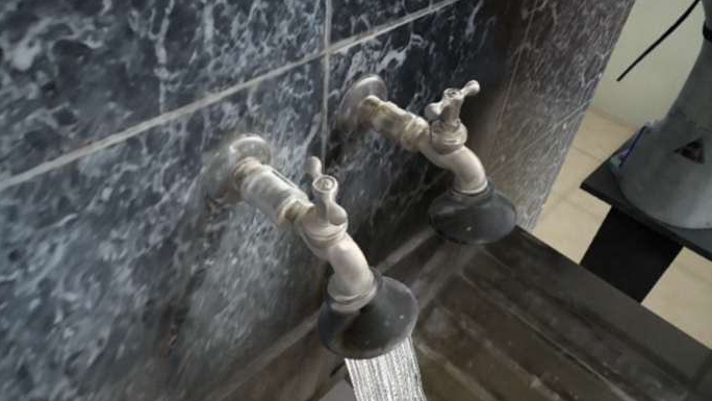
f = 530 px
<question>For this image, is the tap handle at pixel x=449, y=104 less than 900 mm away from the camera?</question>
<answer>Yes.</answer>
<question>the depth at the surface at x=605, y=358? Answer in a sentence.</question>
<answer>The surface at x=605, y=358 sits about 688 mm away.</answer>
<question>What's the camera depth reading for the surface at x=253, y=189? Tell me briefly.</question>
<answer>Approximately 382 mm.</answer>
